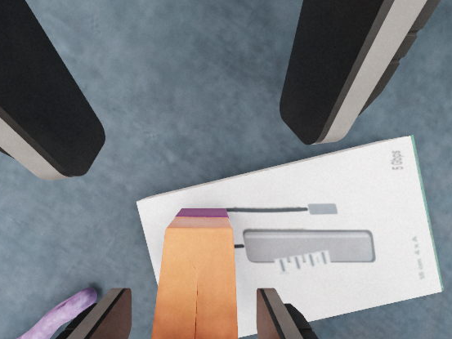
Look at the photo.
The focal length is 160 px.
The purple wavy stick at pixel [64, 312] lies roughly 13 cm from the fingertips.
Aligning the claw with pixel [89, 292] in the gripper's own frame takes 9 cm to the left and 4 cm down.
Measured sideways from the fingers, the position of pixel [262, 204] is 4 cm to the right.
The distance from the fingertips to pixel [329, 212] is 10 cm.
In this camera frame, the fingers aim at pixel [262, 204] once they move up.
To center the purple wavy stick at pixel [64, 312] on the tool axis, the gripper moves 10 cm to the left and 5 cm down.
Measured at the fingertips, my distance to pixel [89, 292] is 11 cm.
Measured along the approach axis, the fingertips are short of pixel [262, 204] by 5 cm.
